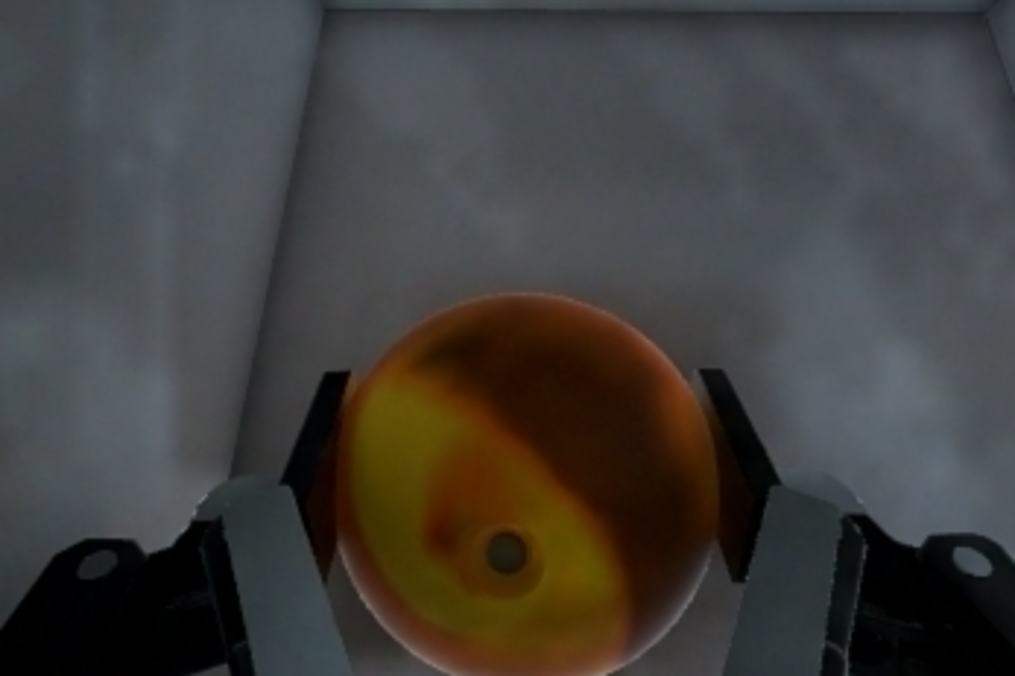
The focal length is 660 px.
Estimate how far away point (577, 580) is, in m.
0.104
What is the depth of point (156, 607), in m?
0.092
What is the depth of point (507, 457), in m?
0.105
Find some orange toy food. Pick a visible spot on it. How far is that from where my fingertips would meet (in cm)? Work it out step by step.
Where the fingertips would meet: pixel (523, 383), depth: about 15.0 cm
Orange toy food: pixel (507, 548), depth: about 10.6 cm
Ahead = object depth - fingertip depth = 10.6 - 15.0 = -4.4 cm
Right of the fingertips: about -0.3 cm
Down from the fingertips: about 2.0 cm
Total distance = sqrt(ahead^2 + right^2 + down^2) = sqrt((-4.4)^2 + (-0.3)^2 + 2.0^2) = 4.8 cm
